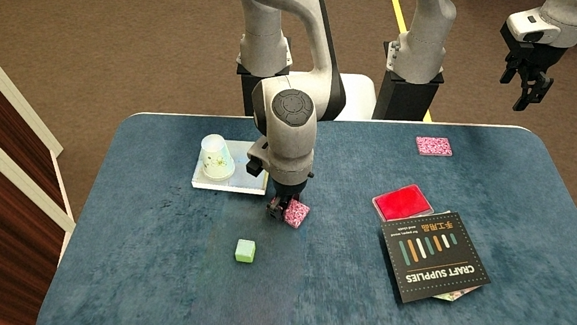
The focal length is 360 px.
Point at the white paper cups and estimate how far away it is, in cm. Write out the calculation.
Position in the image: (221, 160)
Endpoints: (216, 134), (218, 178)
Apparent size = √((218 - 216)² + (178 - 134)²) = 44 px
Actual size ≈ 10.8 cm
Distance = focal length × actual size / apparent size = 360 × 10.8 / 44 = 88.4 cm
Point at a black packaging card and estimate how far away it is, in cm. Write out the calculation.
Position in the image: (432, 271)
Endpoints: (427, 216), (444, 293)
Apparent size = √((444 - 427)² + (293 - 216)²) = 79 px
Actual size ≈ 17.2 cm
Distance = focal length × actual size / apparent size = 360 × 17.2 / 79 = 78.4 cm
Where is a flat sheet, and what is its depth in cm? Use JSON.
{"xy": [453, 296], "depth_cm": 72.4}
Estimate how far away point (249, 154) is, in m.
0.713
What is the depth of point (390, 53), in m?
1.222
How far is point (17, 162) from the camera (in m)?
1.282
